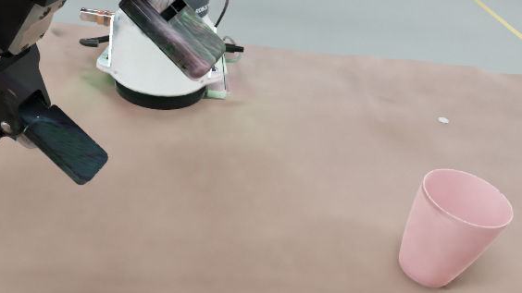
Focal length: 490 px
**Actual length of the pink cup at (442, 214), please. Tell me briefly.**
Around 12 centimeters long.

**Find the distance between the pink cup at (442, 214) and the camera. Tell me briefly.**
It's roughly 45 centimeters from the lens.

